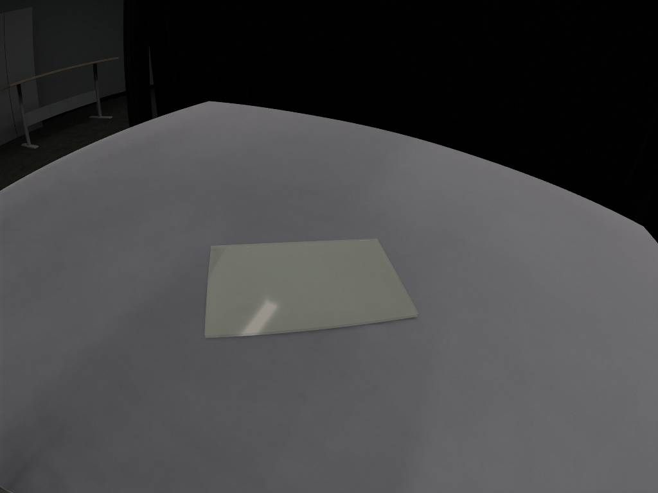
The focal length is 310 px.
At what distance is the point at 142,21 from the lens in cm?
84.1

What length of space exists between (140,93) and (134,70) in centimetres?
10.3

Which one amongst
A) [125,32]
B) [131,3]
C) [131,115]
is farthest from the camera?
[131,115]

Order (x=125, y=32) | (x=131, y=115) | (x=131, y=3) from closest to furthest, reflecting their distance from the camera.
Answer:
1. (x=131, y=3)
2. (x=125, y=32)
3. (x=131, y=115)

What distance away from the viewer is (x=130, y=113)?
105.0 cm

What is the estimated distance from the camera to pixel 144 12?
0.830m

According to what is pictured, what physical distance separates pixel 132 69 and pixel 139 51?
0.258ft

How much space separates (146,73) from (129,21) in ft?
0.802

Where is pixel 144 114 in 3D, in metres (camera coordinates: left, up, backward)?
(0.773, 0.552, -1.065)

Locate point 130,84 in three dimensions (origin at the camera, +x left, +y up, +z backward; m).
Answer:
(0.808, 0.659, -0.967)

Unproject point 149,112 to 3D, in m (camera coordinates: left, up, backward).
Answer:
(0.762, 0.571, -1.087)

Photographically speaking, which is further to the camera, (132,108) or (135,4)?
(132,108)

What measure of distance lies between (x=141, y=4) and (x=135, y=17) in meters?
0.063

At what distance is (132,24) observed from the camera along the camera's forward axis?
0.813m

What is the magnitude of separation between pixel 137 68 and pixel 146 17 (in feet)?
0.714

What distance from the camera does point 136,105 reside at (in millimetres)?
1013

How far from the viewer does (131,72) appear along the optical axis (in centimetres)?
93.5

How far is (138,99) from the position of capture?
1.004m

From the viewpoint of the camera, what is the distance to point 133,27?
82.0 centimetres

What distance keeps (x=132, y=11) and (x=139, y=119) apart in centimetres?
46.1

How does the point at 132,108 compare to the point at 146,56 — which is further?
the point at 132,108

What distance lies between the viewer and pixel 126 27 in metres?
0.825

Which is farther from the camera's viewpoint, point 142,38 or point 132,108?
point 132,108
